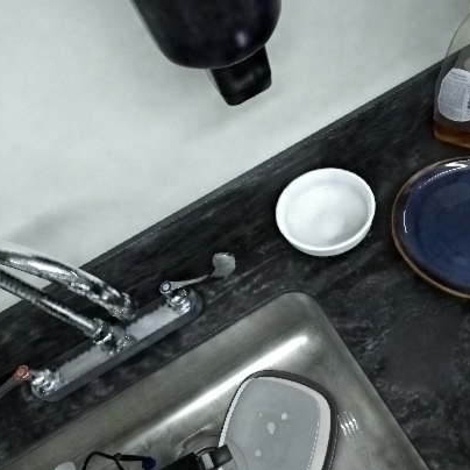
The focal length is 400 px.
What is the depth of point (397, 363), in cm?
48.4
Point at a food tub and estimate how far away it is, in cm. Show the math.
Location: (269, 417)
Edges: (223, 423), (333, 460)
Apparent span = √((333 - 223)² + (460 - 423)²) = 116 px
True span ≈ 16.2 cm
Depth = focal length · true span / apparent span = 400 · 16.2 / 116 = 55.9 cm
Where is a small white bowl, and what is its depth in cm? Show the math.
Location: (320, 229)
Edges: (276, 212), (374, 212)
Apparent span = 374 - 276 = 98 px
True span ≈ 13.5 cm
Depth = focal length · true span / apparent span = 400 · 13.5 / 98 = 55.1 cm
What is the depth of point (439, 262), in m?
0.526
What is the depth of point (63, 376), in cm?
53.5
